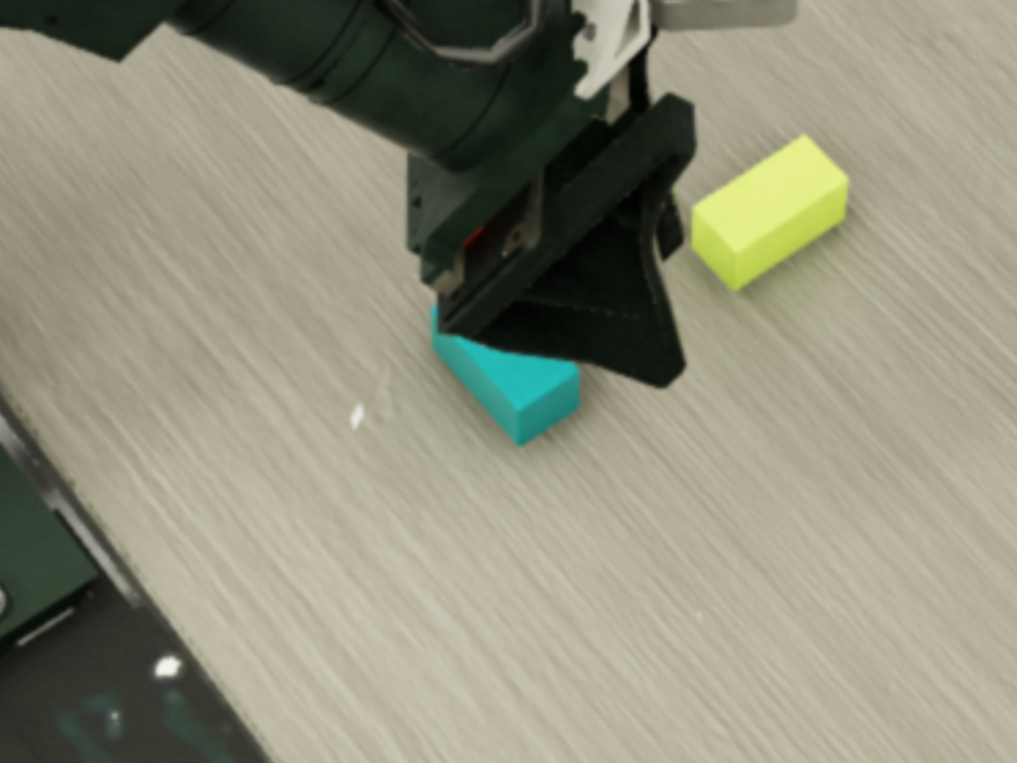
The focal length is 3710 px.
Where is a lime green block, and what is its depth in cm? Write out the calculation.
Position in the image: (736, 220)
Endpoints: (701, 256), (838, 167)
Apparent span = sqrt((838 - 701)^2 + (256 - 167)^2) = 163 px
Physical span: about 5.7 cm
Distance from the camera = focal length * physical span / apparent span = 3710 * 5.7 / 163 = 129.7 cm
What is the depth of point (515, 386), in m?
1.240
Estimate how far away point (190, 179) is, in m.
1.324
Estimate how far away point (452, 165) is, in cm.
107.0
